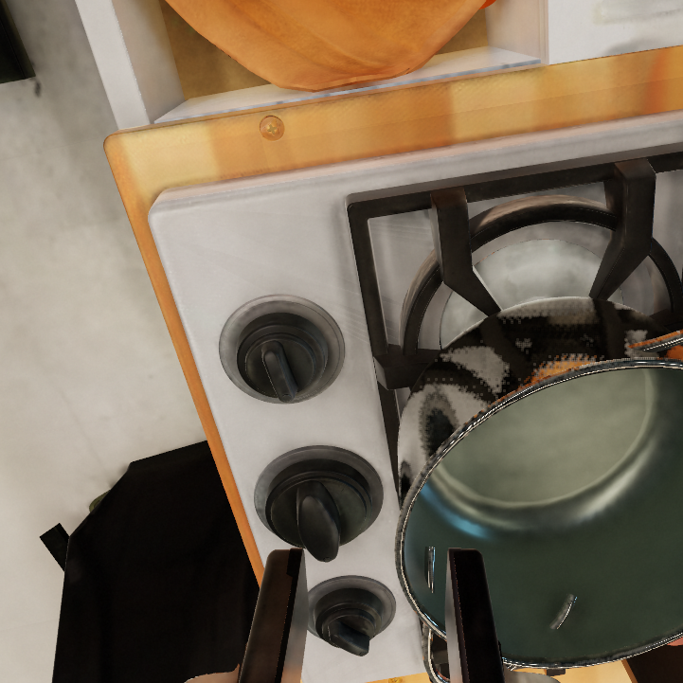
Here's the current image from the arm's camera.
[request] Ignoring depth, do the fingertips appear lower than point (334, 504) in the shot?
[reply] Yes.
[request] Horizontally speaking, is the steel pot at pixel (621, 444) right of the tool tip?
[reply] Yes.
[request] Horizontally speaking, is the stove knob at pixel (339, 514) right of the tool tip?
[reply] No.
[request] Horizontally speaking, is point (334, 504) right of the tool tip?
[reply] No.
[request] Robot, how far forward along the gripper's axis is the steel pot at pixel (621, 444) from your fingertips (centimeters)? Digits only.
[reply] 11.4
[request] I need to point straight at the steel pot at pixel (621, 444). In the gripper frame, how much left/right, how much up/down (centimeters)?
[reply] 10.1 to the right and 5.2 down
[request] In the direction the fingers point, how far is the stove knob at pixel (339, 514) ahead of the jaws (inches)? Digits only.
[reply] 4.5
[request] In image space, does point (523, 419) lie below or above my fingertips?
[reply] Above.
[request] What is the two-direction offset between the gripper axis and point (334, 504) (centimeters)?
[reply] 2.2 to the left and 8.4 down
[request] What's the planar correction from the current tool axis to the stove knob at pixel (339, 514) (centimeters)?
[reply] 2.0 to the left and 9.1 down
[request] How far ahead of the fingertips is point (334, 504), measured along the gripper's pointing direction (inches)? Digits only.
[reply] 4.5
